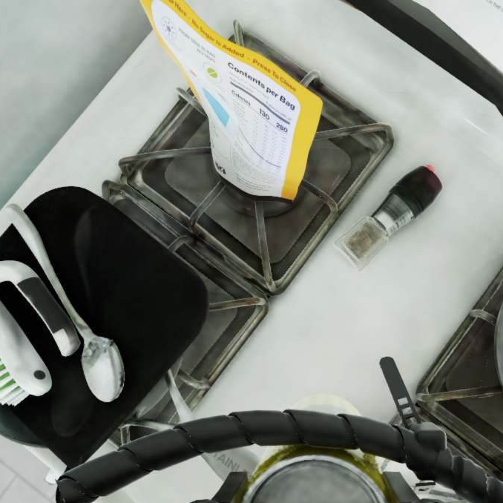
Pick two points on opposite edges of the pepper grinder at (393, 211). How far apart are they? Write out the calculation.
Real size ≈ 12.2 cm
Opposite edges: (344, 259), (434, 173)
Size in the image = sqrt((434 - 344)^2 + (259 - 173)^2) = 124 px
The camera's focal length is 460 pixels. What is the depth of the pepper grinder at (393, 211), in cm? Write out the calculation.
Depth = focal length * real size / size in the image = 460 * 12.2 / 124 = 45.3 cm
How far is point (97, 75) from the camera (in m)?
0.524
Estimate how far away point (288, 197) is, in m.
0.436
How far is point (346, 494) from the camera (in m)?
0.153
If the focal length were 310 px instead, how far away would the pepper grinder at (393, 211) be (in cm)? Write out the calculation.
Depth = focal length * real size / size in the image = 310 * 12.2 / 124 = 30.5 cm
